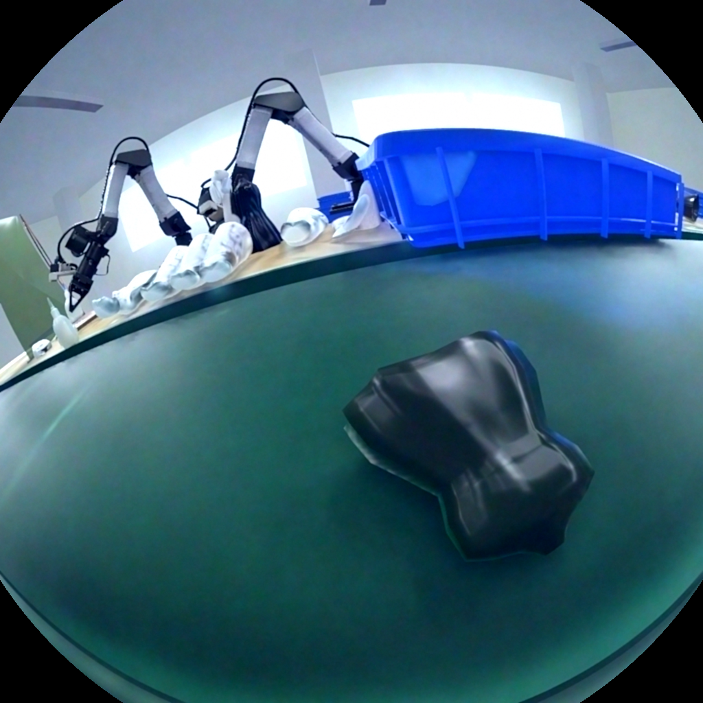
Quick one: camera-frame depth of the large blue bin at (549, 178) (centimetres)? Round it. 25 centimetres
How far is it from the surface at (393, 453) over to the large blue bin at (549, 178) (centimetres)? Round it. 38 centimetres
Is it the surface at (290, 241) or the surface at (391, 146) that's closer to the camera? the surface at (391, 146)
